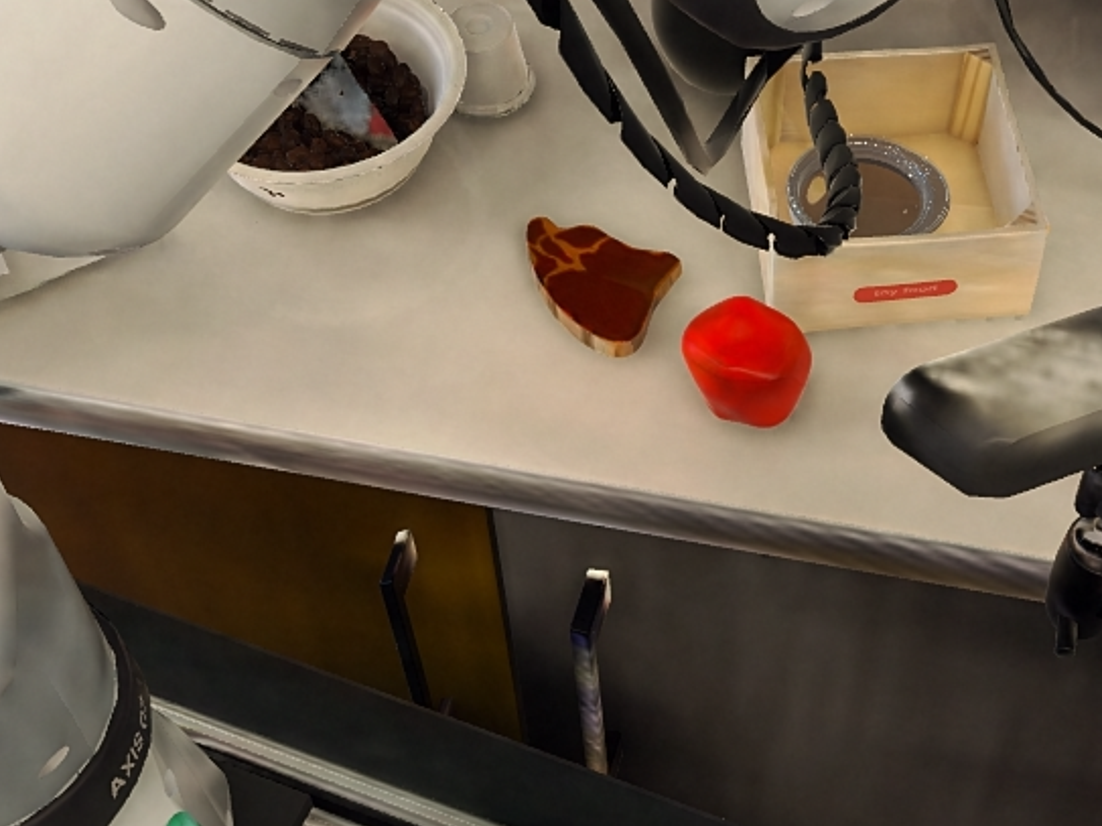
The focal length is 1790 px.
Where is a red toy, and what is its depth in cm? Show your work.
Location: (727, 356)
Opposite edges: (720, 301), (781, 422)
Size in the image = √((781 − 720)² + (422 − 301)²) = 136 px
Actual size ≈ 6.4 cm
Depth = focal length × actual size ÷ size in the image = 1790 × 6.4 ÷ 136 = 84.2 cm
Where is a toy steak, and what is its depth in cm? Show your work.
Location: (603, 291)
Opposite edges: (529, 266), (655, 310)
Size in the image = √((655 − 529)² + (310 − 266)²) = 133 px
Actual size ≈ 6.8 cm
Depth = focal length × actual size ÷ size in the image = 1790 × 6.8 ÷ 133 = 91.5 cm
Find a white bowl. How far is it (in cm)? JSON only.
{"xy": [429, 37], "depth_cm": 95.0}
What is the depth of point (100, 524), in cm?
98.4
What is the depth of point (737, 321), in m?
0.835
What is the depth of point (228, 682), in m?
0.874
